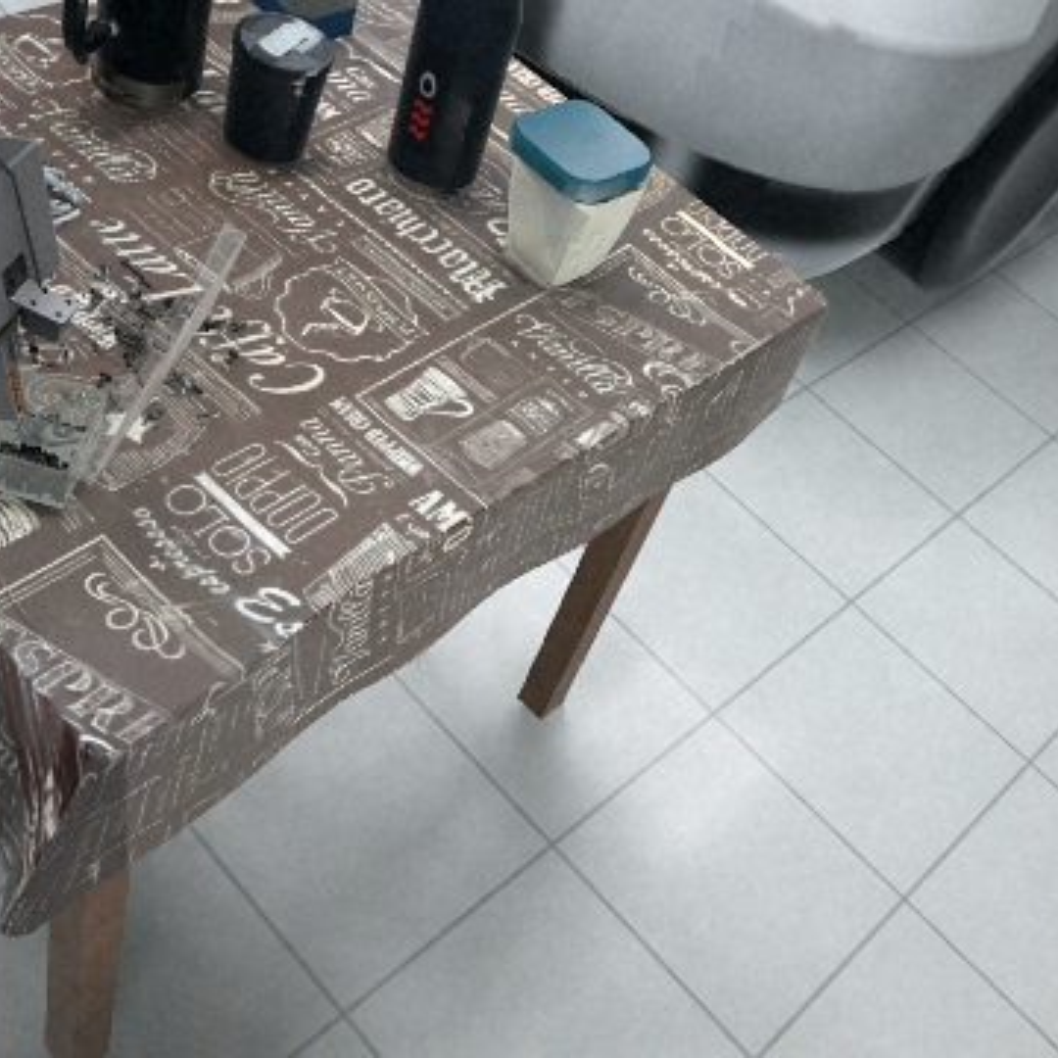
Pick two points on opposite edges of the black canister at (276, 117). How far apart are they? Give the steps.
Actual size ≈ 7.5 cm
Endpoints: (226, 103), (311, 128)
Size in the image = √((311 - 226)² + (128 - 103)²) = 89 px
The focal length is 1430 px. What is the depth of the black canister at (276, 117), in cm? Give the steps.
Depth = focal length · actual size / size in the image = 1430 · 7.5 / 89 = 120.5 cm
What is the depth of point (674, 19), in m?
2.042
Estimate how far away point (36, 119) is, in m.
1.230
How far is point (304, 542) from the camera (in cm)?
100.6
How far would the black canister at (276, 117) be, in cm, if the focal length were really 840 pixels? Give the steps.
Depth = focal length · actual size / size in the image = 840 · 7.5 / 89 = 70.8 cm
